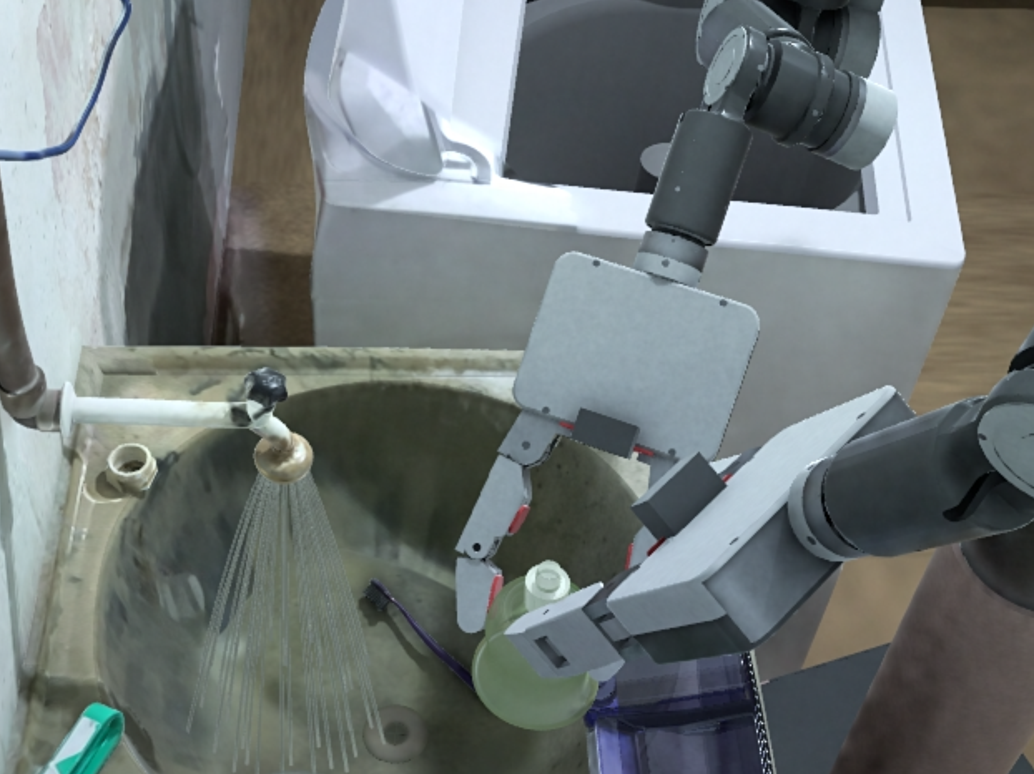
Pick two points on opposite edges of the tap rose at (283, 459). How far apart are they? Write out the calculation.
Physical span ≈ 4.3 cm
Edge pixels: (256, 465), (312, 453)
Span in the image = √((312 − 256)² + (465 − 453)²) = 57 px
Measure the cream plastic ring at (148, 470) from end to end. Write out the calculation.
Physical span ≈ 4.3 cm
Edge pixels: (106, 472), (156, 462)
Span in the image = √((156 − 106)² + (472 − 462)²) = 51 px
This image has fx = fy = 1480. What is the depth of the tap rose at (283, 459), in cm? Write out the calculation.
Distance = focal length × physical span ÷ span in the image = 1480 × 4.3 ÷ 57 = 111.6 cm
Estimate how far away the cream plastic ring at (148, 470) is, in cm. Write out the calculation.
Distance = focal length × physical span ÷ span in the image = 1480 × 4.3 ÷ 51 = 124.8 cm
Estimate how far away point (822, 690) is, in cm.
187.5
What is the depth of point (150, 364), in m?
1.40
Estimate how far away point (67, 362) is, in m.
1.33
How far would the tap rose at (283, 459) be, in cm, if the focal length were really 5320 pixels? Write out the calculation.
Distance = focal length × physical span ÷ span in the image = 5320 × 4.3 ÷ 57 = 401.3 cm
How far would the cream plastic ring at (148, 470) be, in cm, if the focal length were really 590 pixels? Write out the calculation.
Distance = focal length × physical span ÷ span in the image = 590 × 4.3 ÷ 51 = 49.7 cm
